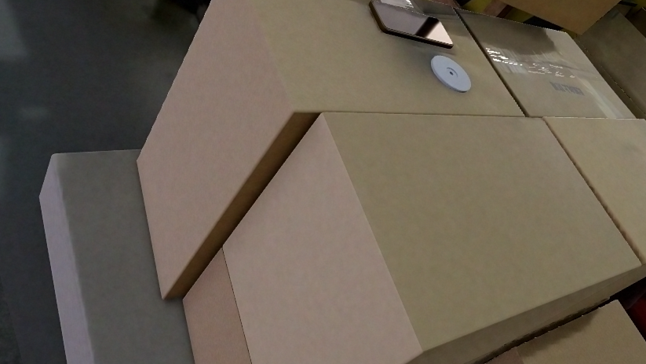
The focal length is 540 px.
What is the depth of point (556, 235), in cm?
74.2
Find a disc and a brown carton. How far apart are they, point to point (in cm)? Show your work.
Disc: at (461, 81), depth ≈ 89.5 cm
Brown carton: at (510, 229), depth ≈ 69.3 cm
Difference across the image ≈ 20.6 cm
Depth difference = 89.5 − 69.3 = 20.2 cm
Distance = √(difference across the image² + depth difference²) = √(20.6² + 20.2²) = 28.9 cm
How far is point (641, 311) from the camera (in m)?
1.42
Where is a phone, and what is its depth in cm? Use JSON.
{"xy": [399, 18], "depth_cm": 91.3}
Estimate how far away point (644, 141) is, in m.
1.16
